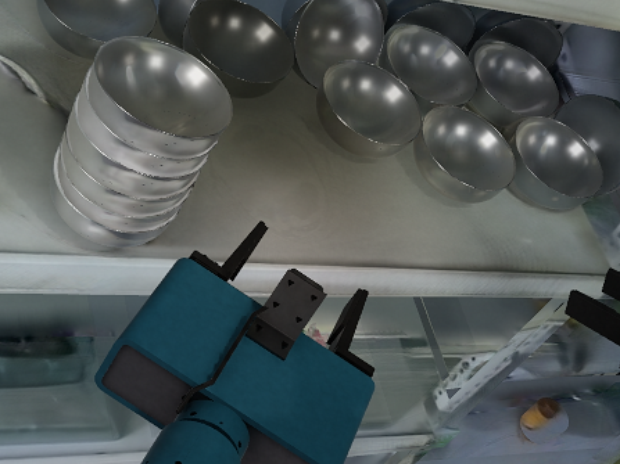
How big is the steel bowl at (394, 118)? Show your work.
Physical size ~ 11.7 cm
Edge pixels: (326, 70), (404, 148)
Size in the image = sqrt((404 - 326)**2 + (148 - 70)**2) = 110 px
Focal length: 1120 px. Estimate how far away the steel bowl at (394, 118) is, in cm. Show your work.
Depth = focal length * physical size / size in the image = 1120 * 11.7 / 110 = 119.1 cm
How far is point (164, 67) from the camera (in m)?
0.921
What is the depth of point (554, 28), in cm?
130.3
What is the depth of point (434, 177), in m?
1.159
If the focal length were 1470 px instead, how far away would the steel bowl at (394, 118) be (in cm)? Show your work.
Depth = focal length * physical size / size in the image = 1470 * 11.7 / 110 = 156.4 cm
